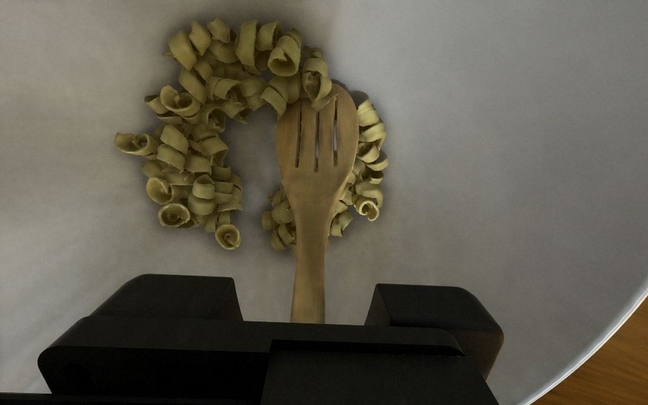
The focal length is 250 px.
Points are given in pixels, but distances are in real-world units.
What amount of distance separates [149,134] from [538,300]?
9.75 inches

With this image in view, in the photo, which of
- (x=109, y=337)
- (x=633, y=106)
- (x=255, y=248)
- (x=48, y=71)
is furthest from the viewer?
(x=255, y=248)

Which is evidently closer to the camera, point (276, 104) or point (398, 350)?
point (398, 350)

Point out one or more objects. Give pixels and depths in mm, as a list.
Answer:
- wooden spoon (310,215): 157 mm
- yellow pasta (205,121): 184 mm

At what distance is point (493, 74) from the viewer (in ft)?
0.34

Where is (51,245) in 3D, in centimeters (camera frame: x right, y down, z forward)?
(-15.3, 2.4, 13.8)

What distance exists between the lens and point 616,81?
0.07 meters

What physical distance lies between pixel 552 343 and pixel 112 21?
252mm

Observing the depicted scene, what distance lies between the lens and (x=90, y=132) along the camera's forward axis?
151 mm

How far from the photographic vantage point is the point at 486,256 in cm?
12.2

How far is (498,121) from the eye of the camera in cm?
10.9

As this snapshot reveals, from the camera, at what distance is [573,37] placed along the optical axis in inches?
2.99

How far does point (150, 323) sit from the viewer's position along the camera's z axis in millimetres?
36

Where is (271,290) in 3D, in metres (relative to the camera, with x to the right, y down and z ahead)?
(-0.043, 0.073, 0.204)

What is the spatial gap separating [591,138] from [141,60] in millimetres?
225

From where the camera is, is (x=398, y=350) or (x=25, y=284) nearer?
(x=398, y=350)

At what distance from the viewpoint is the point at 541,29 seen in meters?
0.08

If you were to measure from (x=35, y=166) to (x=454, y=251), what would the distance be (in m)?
0.23
